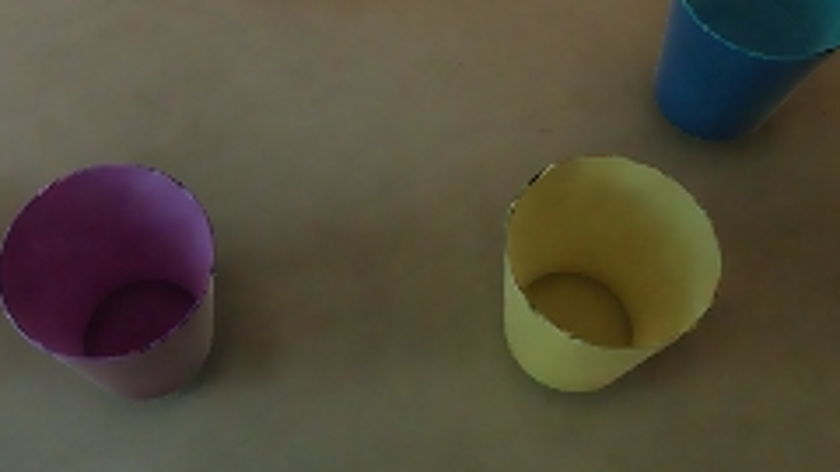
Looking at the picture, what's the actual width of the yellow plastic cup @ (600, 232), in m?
About 0.077 m.
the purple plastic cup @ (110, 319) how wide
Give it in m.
Looks like 0.086 m.
